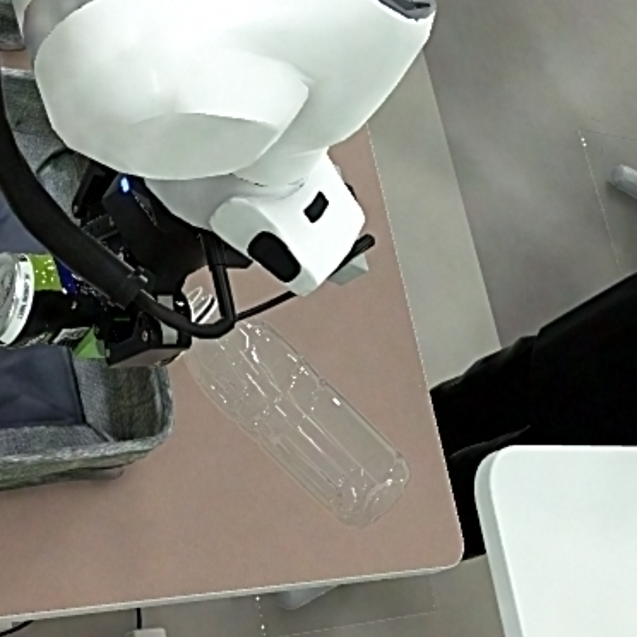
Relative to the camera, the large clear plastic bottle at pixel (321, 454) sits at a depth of 1005 millimeters.
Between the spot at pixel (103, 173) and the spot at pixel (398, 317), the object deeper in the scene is the spot at pixel (398, 317).
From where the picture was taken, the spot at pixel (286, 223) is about 657 millimeters away.
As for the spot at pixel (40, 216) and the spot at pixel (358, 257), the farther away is the spot at pixel (358, 257).
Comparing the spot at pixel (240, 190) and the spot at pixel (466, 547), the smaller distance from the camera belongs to the spot at pixel (240, 190).
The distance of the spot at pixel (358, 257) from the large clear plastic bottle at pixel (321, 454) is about 284 millimeters.
